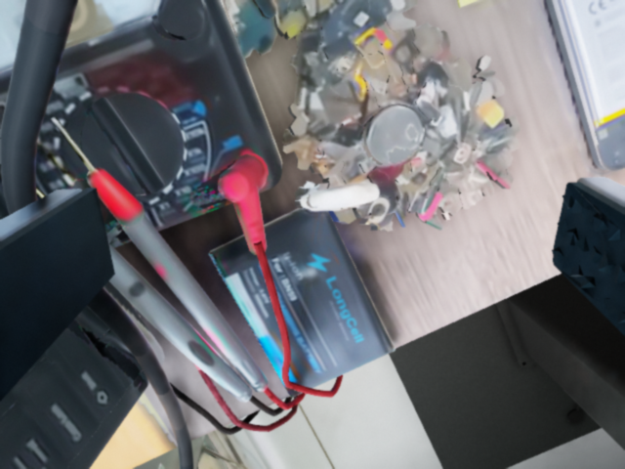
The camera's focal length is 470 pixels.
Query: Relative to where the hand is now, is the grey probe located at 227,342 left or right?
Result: I'd say left.
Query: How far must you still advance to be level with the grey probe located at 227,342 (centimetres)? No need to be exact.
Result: Approx. 9 cm.
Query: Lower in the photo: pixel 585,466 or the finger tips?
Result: Pixel 585,466 is lower in the photo.
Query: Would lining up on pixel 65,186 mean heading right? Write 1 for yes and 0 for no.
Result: 0
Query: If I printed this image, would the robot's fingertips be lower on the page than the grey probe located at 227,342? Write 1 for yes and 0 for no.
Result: 0.
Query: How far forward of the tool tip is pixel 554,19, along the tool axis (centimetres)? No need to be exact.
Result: It's 14 cm.
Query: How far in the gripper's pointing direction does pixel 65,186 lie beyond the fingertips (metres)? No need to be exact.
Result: About 0.08 m, forward only.
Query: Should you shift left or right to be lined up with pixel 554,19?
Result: The answer is right.
